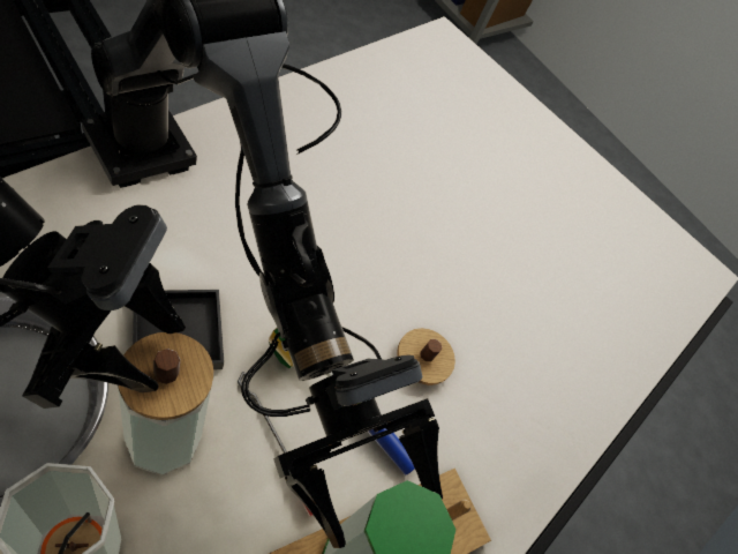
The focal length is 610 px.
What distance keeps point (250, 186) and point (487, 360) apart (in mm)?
437

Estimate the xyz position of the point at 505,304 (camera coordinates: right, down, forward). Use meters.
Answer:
(0.212, 0.042, 0.948)

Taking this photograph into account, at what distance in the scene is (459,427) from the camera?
811mm

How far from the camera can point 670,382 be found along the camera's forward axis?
965mm

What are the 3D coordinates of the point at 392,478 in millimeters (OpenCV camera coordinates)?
(29, 246, 748)

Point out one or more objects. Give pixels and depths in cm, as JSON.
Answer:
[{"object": "translucent teal container", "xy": [142, 439], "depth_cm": 58.7}]

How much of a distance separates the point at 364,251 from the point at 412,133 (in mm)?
291

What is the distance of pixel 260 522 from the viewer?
2.226 feet

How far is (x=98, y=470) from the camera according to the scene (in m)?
0.660

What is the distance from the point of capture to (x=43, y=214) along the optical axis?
2.636 feet

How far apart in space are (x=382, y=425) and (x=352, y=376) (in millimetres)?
100

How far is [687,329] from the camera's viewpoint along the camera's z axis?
3.387 feet

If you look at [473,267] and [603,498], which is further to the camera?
[603,498]

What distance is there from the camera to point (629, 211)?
1155 mm

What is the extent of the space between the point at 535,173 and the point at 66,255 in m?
0.900

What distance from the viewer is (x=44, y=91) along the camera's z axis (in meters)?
0.927

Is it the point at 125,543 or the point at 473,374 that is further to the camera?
the point at 473,374

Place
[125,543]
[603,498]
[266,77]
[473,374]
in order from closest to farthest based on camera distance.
[266,77] < [125,543] < [473,374] < [603,498]
